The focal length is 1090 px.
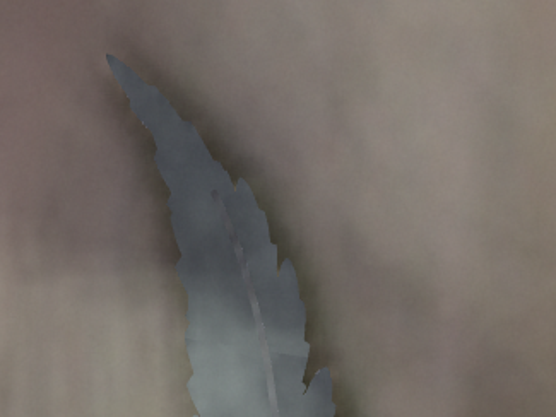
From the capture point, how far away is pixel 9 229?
106 millimetres

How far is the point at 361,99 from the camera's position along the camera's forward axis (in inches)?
4.23

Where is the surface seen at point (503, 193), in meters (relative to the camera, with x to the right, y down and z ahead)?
(0.022, -0.001, 0.106)

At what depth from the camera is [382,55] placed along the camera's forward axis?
0.108 m

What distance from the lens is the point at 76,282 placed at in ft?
0.346

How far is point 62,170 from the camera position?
107 mm

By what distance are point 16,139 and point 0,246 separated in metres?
0.011

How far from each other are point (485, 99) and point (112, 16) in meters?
0.037

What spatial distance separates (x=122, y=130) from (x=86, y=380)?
0.024 meters

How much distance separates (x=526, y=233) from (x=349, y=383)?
2.3cm

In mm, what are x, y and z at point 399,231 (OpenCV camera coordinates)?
(12, 2, 106)

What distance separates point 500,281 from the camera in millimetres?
105

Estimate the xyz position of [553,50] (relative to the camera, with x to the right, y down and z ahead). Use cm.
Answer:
(2.7, -1.5, 10.8)

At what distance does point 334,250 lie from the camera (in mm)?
106

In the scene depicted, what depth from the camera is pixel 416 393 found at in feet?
0.341

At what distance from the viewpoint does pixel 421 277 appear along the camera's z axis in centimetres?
10.5

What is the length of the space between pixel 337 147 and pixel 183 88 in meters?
0.016
